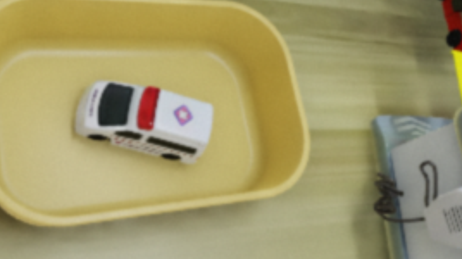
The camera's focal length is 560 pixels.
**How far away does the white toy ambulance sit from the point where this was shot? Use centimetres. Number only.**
40.3

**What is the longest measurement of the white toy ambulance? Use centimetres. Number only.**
10.1

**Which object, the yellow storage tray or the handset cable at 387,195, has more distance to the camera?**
handset cable

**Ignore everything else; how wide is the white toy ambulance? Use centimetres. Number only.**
5.2

